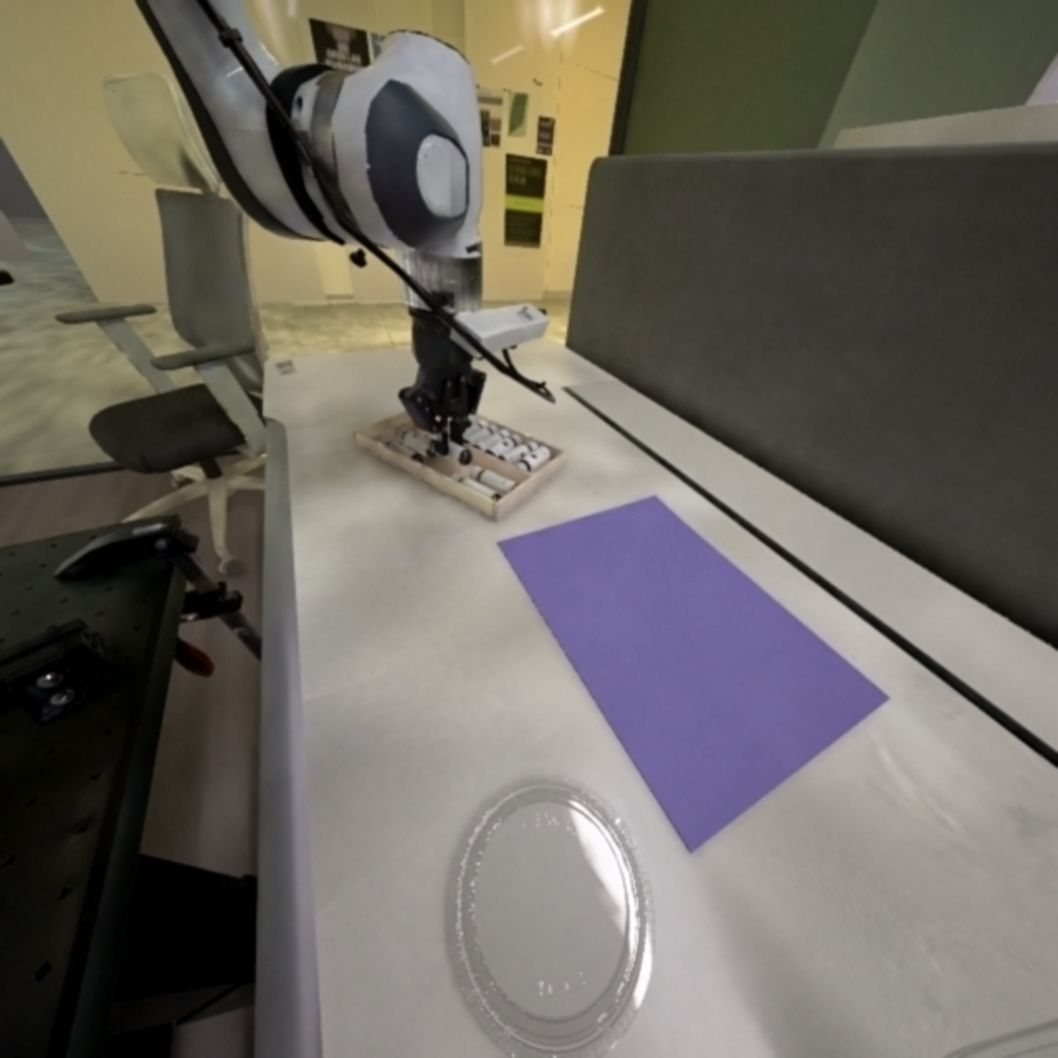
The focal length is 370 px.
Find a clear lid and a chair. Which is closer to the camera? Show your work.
Clear lid: pixel (559, 903), depth: about 22.8 cm
Chair: pixel (200, 290), depth: about 120.4 cm
Depths: 22.8 < 120.4
Answer: clear lid
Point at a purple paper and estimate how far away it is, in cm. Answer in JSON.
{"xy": [721, 675], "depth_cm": 35.1}
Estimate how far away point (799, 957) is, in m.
0.22
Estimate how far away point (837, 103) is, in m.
1.05
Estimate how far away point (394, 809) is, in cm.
25.7
